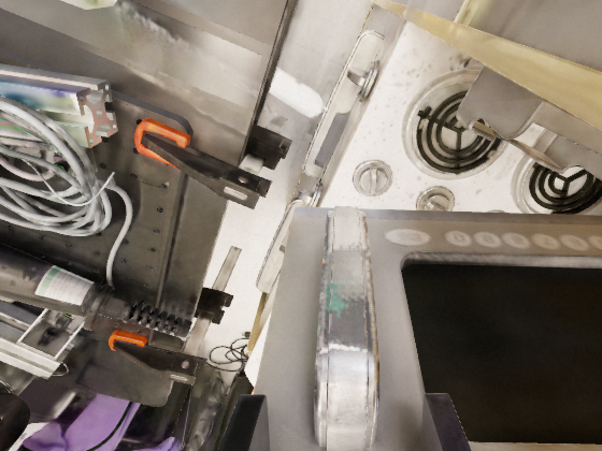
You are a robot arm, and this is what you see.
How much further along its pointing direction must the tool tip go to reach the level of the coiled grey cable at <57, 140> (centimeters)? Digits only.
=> 14.7
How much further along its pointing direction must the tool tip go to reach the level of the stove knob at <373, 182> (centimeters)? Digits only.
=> 37.0
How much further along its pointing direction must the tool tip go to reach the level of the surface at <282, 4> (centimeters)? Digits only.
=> 19.7
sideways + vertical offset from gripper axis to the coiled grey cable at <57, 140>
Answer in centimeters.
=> left 17.9 and up 6.5
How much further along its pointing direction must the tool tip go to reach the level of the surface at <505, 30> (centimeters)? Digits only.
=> 10.5
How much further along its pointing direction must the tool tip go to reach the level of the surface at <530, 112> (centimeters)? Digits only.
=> 7.0
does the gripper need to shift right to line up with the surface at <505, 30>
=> Yes.
